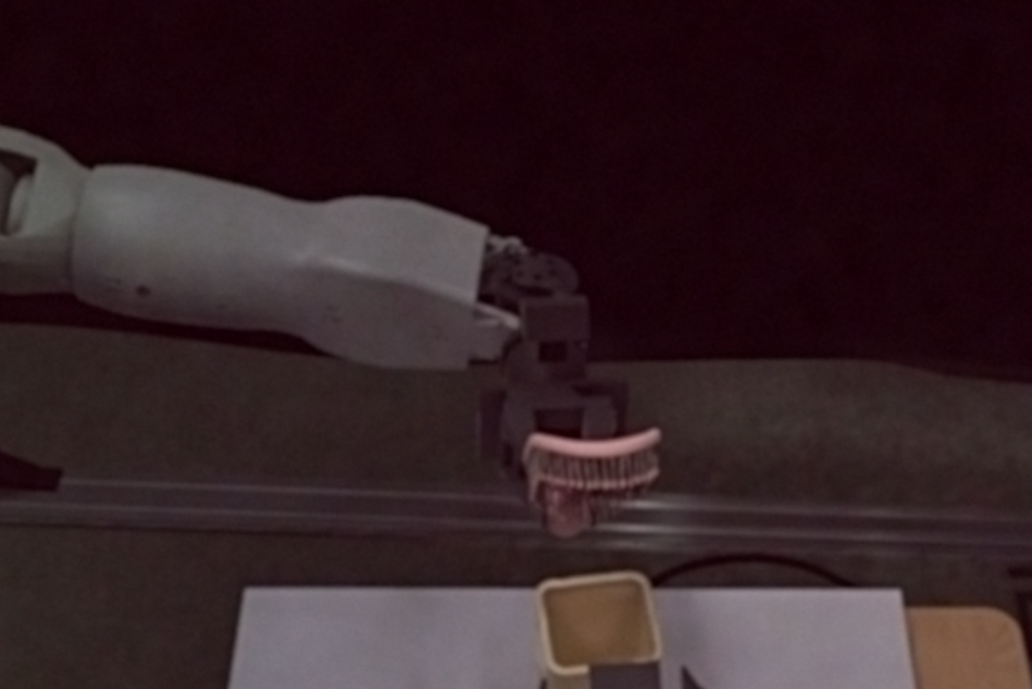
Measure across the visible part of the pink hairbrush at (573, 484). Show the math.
Physical span ≈ 7.2 cm
Edge pixels: (530, 486), (649, 481)
Apparent span = √((649 − 530)² + (486 − 481)²) = 119 px
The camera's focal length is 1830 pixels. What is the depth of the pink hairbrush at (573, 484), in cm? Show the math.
Depth = focal length × physical span / apparent span = 1830 × 7.2 / 119 = 110.7 cm
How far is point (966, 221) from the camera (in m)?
2.354
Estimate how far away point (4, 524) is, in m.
2.193
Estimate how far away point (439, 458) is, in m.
2.339
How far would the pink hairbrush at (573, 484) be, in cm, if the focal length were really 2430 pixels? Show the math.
Depth = focal length × physical span / apparent span = 2430 × 7.2 / 119 = 147.0 cm
